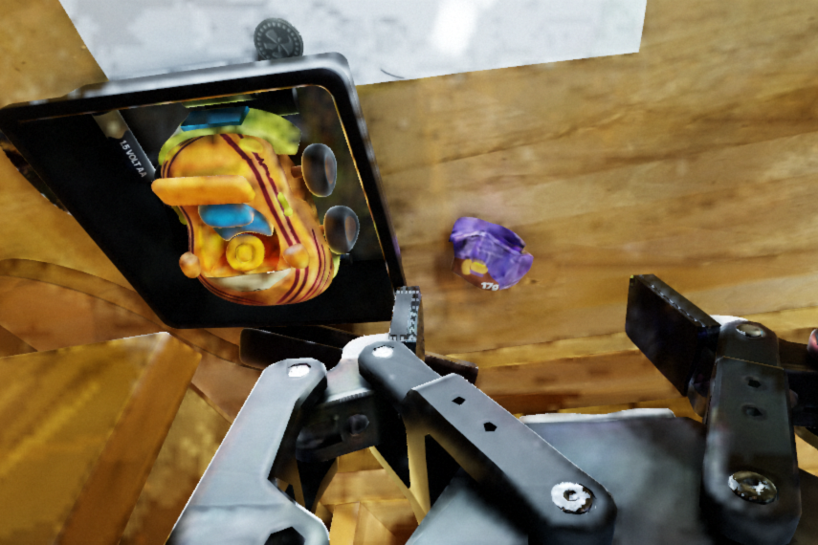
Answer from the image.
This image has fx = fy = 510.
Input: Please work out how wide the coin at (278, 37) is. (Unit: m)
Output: The width across the coin at (278, 37) works out to 0.024 m.
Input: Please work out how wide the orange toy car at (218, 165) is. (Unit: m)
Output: The width across the orange toy car at (218, 165) works out to 0.084 m.
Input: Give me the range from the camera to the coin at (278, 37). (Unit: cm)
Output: The coin at (278, 37) sits 25.4 cm from the camera.
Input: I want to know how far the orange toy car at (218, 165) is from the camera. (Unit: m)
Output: Looking through the camera, the orange toy car at (218, 165) is about 0.240 m away.
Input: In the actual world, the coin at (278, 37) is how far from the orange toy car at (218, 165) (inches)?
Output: The straight-line distance between the coin at (278, 37) and the orange toy car at (218, 165) is 2.9 in.
